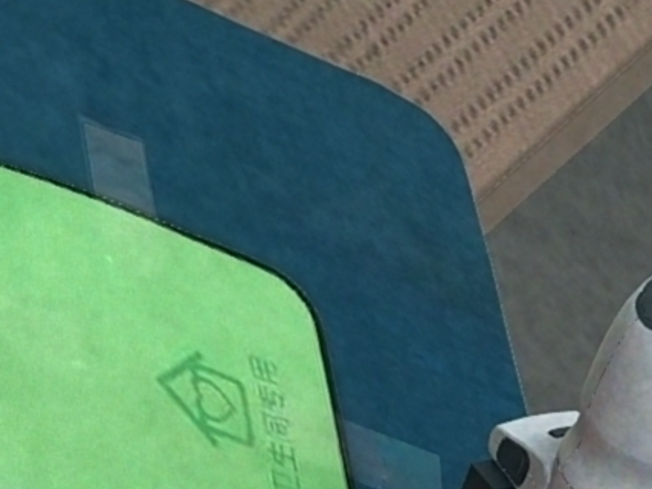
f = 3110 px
As for the spot at pixel 629,315 and the spot at pixel 243,77, the farther away is the spot at pixel 243,77.
The scene depth at the green mat near 220,427 is 2.00 m.
In this image, the depth of the spot at pixel 402,330 is roughly 2.21 m.
The distance separating the green mat near 220,427 and the spot at pixel 220,178 is roughly 0.24 m.
Comparing the spot at pixel 295,104 and the spot at pixel 119,358, the more distant object is the spot at pixel 295,104.
From where the picture was taken, the spot at pixel 220,178 is about 2.17 m away.
